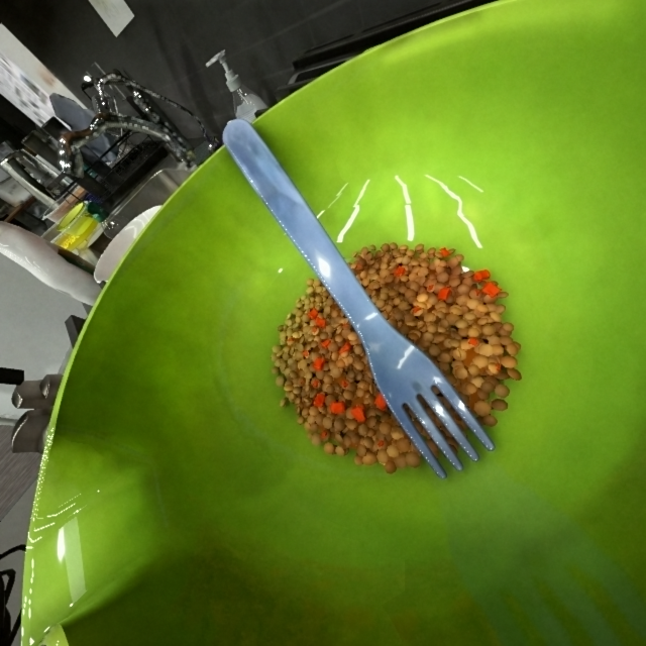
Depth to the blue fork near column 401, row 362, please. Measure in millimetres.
98 millimeters.
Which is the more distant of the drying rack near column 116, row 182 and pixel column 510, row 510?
The drying rack near column 116, row 182.
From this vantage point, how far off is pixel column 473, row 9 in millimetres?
80 millimeters.
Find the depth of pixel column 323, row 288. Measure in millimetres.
151 millimeters.
